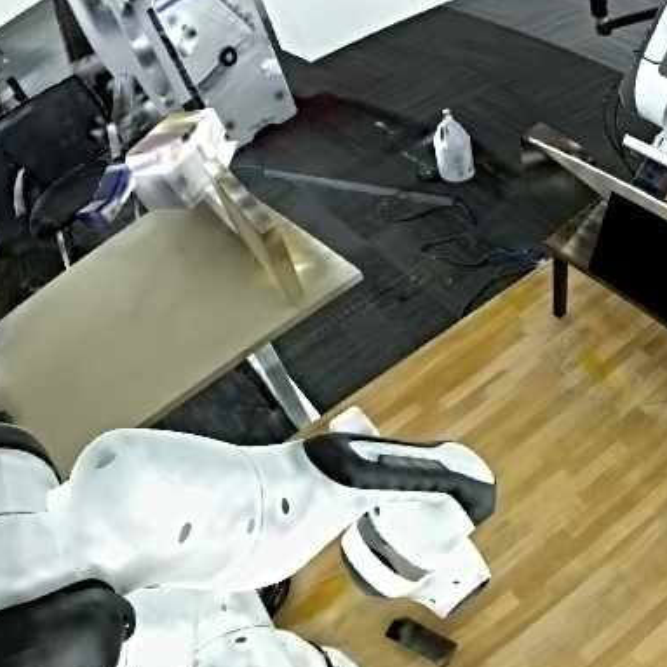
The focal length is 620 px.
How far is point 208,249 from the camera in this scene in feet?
4.851

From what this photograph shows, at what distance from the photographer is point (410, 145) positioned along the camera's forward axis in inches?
116.17

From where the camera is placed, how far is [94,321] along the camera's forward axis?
143.5 centimetres

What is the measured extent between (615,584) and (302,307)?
790 mm

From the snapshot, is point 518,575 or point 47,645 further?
point 518,575

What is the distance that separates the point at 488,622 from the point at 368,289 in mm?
1667

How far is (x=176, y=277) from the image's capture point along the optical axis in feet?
4.740

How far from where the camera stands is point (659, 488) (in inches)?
35.24

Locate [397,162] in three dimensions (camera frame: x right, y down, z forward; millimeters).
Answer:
(306, -822, 2880)

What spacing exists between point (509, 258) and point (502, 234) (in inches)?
5.65

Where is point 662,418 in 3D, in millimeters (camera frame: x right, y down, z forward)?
(578, 133, 970)

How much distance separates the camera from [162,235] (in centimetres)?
157.9

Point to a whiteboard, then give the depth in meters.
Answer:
(641, 230), 0.860 meters

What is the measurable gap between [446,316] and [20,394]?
145.5cm

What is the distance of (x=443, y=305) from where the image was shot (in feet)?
7.351

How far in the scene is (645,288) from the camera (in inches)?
34.80

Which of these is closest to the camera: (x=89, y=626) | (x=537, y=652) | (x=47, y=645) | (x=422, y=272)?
(x=47, y=645)

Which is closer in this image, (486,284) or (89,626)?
(89,626)
